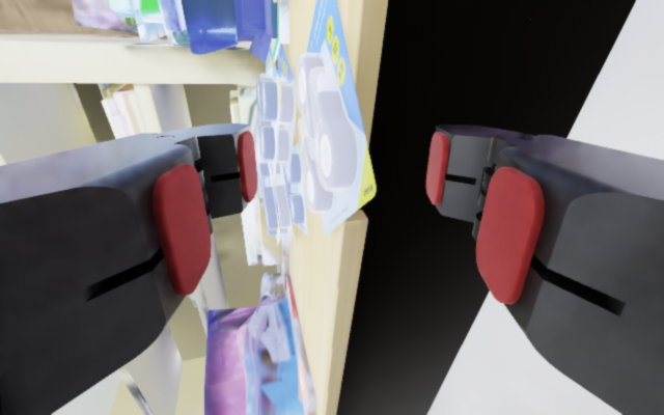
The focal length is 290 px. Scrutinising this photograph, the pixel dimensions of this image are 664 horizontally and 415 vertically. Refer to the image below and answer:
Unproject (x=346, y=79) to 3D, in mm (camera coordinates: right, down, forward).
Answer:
(8, -77, 171)

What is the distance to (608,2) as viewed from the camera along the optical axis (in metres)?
0.217

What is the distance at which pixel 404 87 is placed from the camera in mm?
209

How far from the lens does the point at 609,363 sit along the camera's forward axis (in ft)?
0.178

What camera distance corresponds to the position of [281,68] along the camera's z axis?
399mm

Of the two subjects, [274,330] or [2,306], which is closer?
[2,306]

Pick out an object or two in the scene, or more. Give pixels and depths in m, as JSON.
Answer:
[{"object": "correction tape pack", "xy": [338, 187], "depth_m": 0.174}]

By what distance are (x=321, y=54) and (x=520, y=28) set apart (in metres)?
0.147

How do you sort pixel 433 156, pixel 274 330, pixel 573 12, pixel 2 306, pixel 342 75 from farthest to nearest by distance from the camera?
pixel 274 330
pixel 573 12
pixel 342 75
pixel 433 156
pixel 2 306

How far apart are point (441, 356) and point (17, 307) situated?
0.533 m

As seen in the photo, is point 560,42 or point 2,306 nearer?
point 2,306

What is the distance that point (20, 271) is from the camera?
46mm

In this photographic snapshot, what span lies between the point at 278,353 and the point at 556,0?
0.655m

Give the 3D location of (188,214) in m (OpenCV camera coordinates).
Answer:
(-0.040, 0.002, 0.079)

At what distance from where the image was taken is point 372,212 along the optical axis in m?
0.264

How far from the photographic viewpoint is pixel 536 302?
6.4cm

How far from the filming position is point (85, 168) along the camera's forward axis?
63mm

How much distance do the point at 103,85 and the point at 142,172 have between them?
0.625 meters
